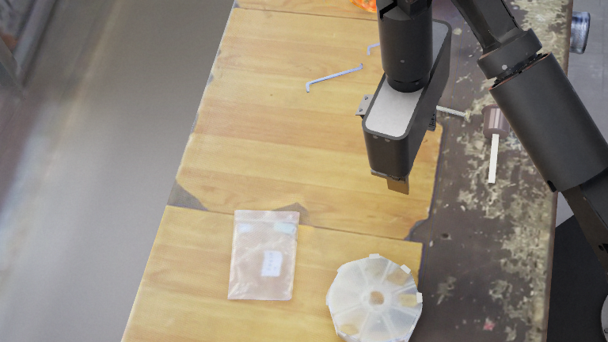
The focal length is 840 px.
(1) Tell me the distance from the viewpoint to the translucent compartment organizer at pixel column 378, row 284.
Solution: 88.2 cm
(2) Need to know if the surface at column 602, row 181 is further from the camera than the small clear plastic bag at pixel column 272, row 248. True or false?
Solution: False
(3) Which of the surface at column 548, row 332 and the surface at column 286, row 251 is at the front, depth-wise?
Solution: The surface at column 286, row 251
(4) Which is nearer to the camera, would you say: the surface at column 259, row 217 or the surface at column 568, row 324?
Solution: The surface at column 259, row 217
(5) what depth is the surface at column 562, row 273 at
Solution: 173.5 cm
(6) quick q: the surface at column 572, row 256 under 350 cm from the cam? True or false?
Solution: True
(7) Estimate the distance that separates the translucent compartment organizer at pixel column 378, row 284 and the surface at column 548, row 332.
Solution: 91.6 cm
